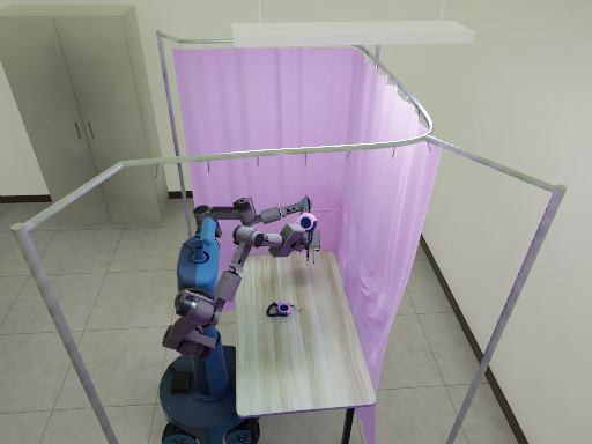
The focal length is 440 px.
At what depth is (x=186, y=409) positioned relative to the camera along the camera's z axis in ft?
7.675

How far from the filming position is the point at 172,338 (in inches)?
63.02

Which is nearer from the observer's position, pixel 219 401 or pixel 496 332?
pixel 496 332

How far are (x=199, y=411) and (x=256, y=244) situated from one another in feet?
4.219

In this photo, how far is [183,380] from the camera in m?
2.434

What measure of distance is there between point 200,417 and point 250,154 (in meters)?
1.771

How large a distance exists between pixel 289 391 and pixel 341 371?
0.257m

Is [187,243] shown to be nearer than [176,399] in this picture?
Yes

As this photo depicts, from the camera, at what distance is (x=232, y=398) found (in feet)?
7.867

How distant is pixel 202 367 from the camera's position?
2262 millimetres

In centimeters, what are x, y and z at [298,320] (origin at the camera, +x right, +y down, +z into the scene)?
(1.5, 50.4, 223.6)

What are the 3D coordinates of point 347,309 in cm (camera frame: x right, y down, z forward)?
(27.0, 45.9, 230.6)

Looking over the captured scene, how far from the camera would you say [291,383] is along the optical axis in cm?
194.5

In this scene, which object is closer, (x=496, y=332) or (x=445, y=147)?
(x=445, y=147)

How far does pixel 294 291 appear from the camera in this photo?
240.2 cm

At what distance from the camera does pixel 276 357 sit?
2.052 meters

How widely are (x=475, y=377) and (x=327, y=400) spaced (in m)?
0.745
